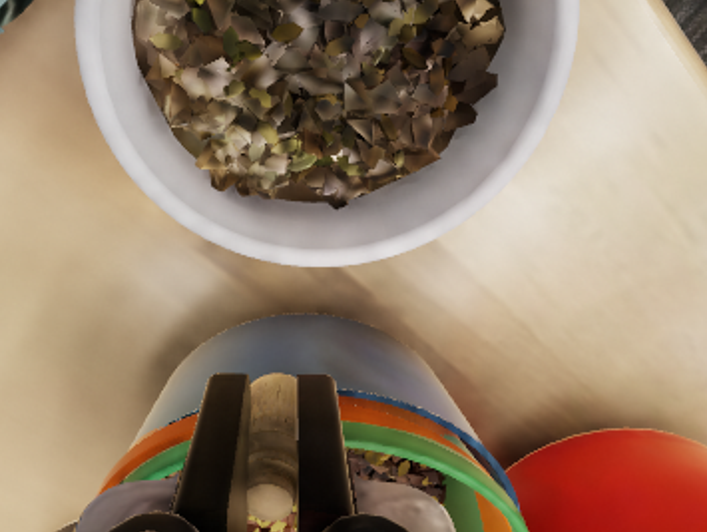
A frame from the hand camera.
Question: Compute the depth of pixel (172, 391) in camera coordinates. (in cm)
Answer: 17.4 centimeters

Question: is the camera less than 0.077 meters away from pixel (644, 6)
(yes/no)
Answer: no

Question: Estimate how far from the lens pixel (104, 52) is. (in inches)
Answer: 3.9 inches

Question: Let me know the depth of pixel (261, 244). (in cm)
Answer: 11.9 centimeters

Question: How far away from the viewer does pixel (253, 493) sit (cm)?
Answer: 10.2 centimeters

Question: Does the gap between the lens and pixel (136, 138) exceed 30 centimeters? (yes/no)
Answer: no

